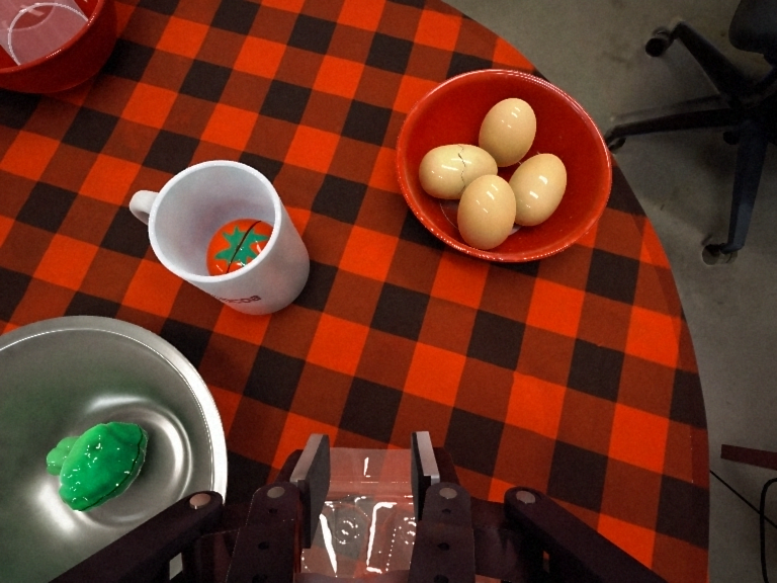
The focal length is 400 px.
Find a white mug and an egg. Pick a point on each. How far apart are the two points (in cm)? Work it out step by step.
White mug: pixel (167, 216), depth ≈ 25.8 cm
Egg: pixel (488, 224), depth ≈ 29.8 cm
Difference in the image plane ≈ 21.7 cm
Depth difference = 29.8 - 25.8 = 4.0 cm
Distance = √(difference in the image plane² + depth difference²) = √(21.7² + 4.0²) = 22.1 cm
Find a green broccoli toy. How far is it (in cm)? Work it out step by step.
Position in the image: (93, 474)
Edge pixels: (84, 433), (113, 489)
Apparent span = √((113 - 84)² + (489 - 433)²) = 63 px
Real span ≈ 4.2 cm
Depth = focal length · real span / apparent span = 400 · 4.2 / 63 = 26.7 cm
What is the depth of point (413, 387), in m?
0.315
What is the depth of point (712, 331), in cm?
107.0
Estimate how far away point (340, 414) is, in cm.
31.0
